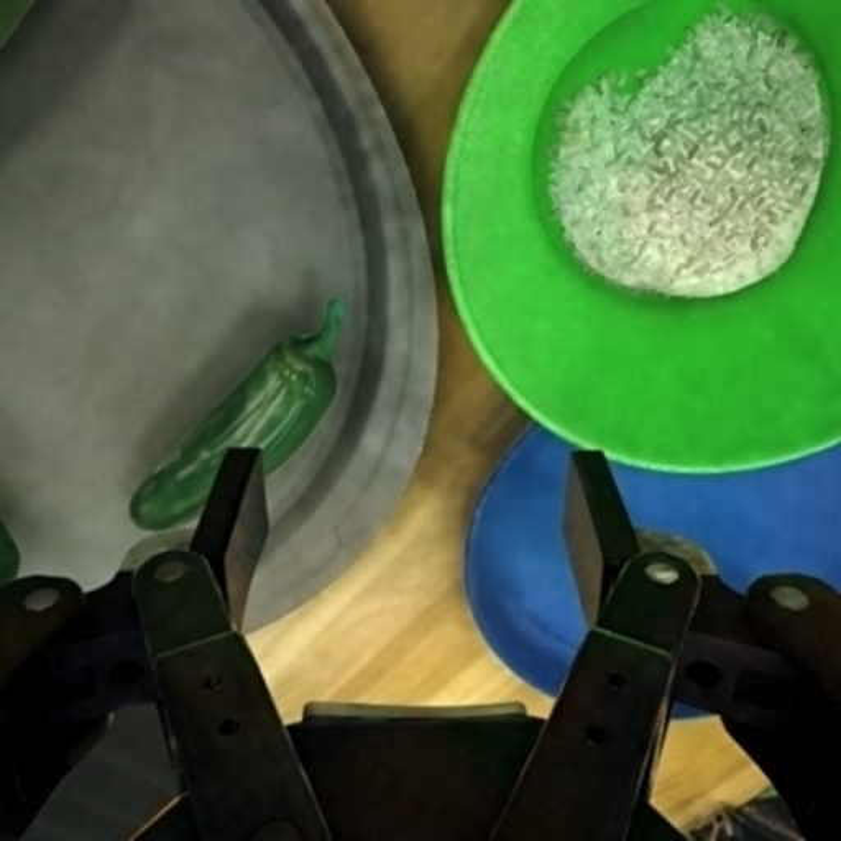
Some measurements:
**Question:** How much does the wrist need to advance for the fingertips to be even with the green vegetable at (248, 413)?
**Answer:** Approx. 86 mm.

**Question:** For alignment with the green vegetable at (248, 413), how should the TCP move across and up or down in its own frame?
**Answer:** 56 mm to the left, 30 mm down.

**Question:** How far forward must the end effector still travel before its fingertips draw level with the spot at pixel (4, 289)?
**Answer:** Approx. 117 mm.

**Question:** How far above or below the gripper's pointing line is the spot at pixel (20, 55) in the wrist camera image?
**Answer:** 77 mm up.

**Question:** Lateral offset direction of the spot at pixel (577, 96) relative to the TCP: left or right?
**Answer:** Right.

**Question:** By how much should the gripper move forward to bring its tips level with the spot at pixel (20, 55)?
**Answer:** Approx. 115 mm.

